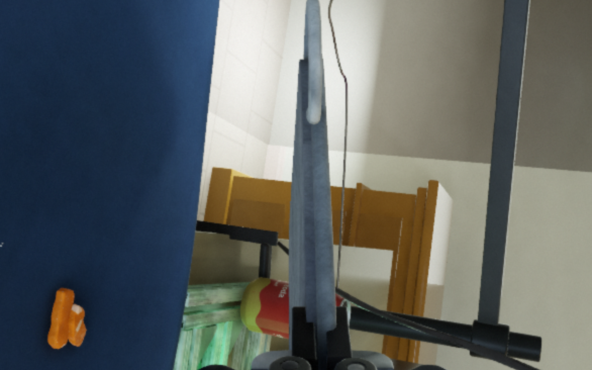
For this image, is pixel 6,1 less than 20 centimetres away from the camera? no
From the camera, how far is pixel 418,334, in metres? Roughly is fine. 0.81 metres
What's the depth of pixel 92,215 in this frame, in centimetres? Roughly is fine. 38 centimetres
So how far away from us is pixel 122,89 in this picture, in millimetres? 390 millimetres
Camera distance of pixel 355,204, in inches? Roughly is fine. 87 inches
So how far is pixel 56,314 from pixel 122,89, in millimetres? 138 millimetres
